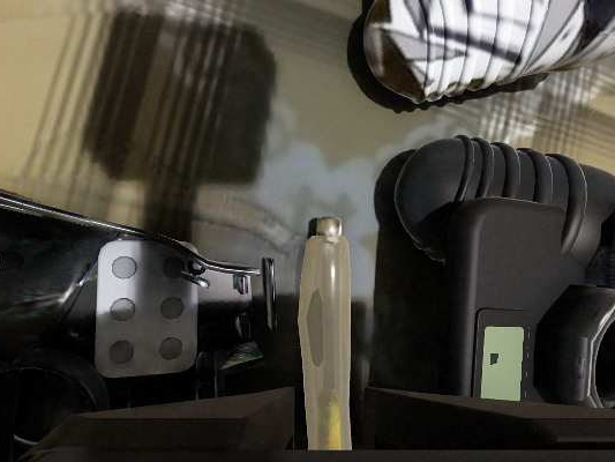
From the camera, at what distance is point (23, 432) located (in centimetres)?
9.3

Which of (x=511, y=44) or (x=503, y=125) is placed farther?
(x=503, y=125)

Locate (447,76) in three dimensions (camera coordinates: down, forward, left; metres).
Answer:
(-0.042, 0.103, -0.038)

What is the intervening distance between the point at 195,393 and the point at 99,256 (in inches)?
1.70

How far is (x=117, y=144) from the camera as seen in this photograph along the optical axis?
0.100m

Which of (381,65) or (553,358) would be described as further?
(381,65)

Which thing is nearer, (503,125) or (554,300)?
(554,300)

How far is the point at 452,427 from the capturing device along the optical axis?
0.049m

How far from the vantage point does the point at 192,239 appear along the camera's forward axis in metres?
0.105

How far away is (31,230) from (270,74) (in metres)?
0.075

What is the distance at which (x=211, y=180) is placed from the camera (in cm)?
10.6

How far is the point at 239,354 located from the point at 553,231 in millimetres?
83

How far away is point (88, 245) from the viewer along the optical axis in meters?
0.089

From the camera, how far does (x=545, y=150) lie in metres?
0.139

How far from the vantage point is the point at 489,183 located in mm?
95

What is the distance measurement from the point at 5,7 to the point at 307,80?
80 millimetres

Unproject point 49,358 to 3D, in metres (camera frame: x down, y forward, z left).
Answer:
(0.029, 0.082, 0.058)
